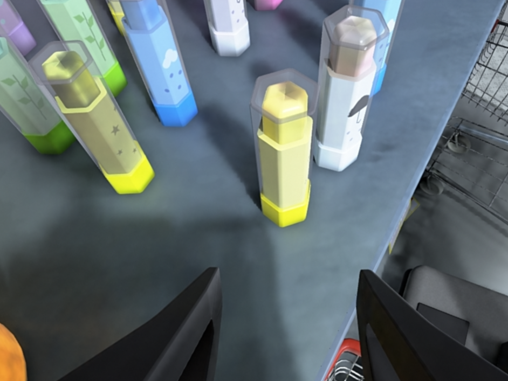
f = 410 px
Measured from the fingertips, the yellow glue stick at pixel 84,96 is 97 mm away.
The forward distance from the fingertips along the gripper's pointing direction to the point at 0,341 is 8 mm.
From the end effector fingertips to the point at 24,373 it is 119 mm.
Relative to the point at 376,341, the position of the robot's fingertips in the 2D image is higher.
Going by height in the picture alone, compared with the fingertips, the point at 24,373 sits lower.
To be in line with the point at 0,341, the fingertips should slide 106 mm left.
